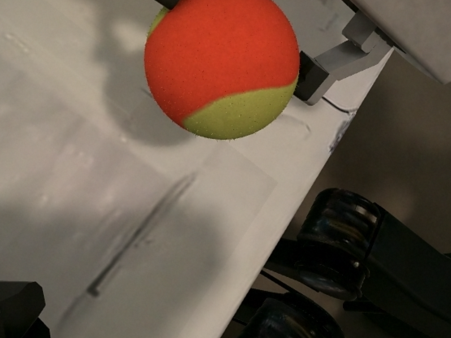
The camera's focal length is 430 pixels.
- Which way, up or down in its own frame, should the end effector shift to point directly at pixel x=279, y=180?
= down
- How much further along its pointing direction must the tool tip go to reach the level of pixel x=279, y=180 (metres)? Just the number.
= 0.229
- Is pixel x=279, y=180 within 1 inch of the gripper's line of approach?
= No.
